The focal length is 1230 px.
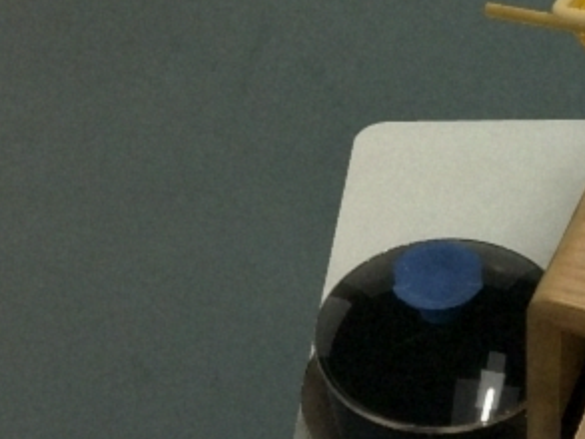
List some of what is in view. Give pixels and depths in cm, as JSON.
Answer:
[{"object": "glass lid", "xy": [440, 330], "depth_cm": 79.1}]

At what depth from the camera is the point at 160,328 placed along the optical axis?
206.6 centimetres

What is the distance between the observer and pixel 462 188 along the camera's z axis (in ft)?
3.49

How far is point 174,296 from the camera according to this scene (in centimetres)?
211.9

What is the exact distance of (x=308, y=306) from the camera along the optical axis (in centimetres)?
205.1

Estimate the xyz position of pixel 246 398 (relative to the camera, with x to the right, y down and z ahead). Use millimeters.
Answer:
(-70, 277, 1921)

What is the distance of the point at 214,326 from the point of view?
2.05 meters

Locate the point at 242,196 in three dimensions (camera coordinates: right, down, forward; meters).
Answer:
(-0.090, -0.042, 2.293)

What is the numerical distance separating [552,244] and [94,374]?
1.17m

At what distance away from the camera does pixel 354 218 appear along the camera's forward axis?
1.06m

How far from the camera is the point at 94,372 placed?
201.4 centimetres

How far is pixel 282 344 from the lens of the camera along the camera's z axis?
2.00 m

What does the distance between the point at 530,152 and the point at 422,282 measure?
13.23 inches
